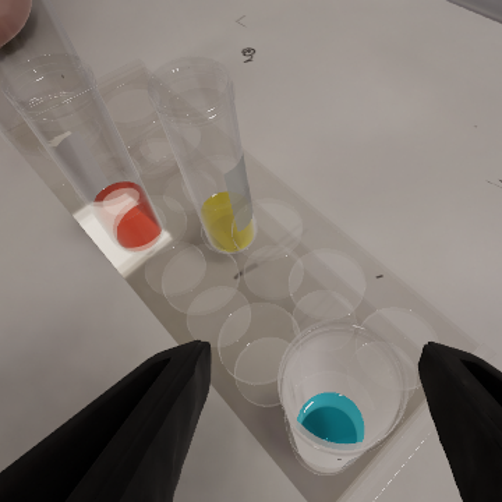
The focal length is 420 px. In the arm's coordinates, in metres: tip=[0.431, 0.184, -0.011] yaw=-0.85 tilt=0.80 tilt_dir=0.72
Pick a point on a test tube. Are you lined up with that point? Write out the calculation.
Test tube: at (349, 367)
Going straight down, the gripper lands at: (313, 432)
Offset right in the image ≈ 0.011 m
Offset up in the image ≈ 0.014 m
Image right, in the arm's axes = (cos(yaw), sin(yaw)) = (cos(-0.85), sin(-0.85)) = (0.660, -0.751)
Image up, in the arm's axes = (-sin(yaw), cos(yaw)) = (0.751, 0.660)
Move = offset right × image right + offset up × image up = 0.011 × (0.660, -0.751) + 0.014 × (0.751, 0.660) = (0.018, 0.001) m
New position = tip + move = (0.431, 0.184) + (0.018, 0.001) = (0.449, 0.185) m
Distance to move = √(0.018² + 0.001²) = 0.018 m
Lined up (within 0.02 m)? 0.018 < 0.02, so yes
